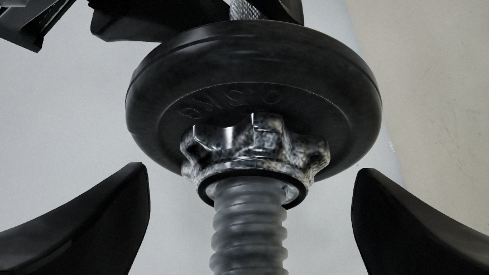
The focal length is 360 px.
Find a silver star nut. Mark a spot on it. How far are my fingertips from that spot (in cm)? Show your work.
Where the fingertips would meet: at (252, 190), depth ≈ 12.5 cm
Silver star nut: at (292, 165), depth ≈ 11.2 cm
Ahead = object depth − fingertip depth = 11.2 − 12.5 = -1.3 cm
Right of the fingertips ≈ 1.3 cm
Down from the fingertips ≈ -1.0 cm
Distance = √(ahead² + right² + down²) = √((-1.3)² + 1.3² + (-1.0)²) = 2.1 cm
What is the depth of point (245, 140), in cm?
10.8
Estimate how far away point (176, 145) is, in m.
0.138
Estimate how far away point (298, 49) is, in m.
0.098
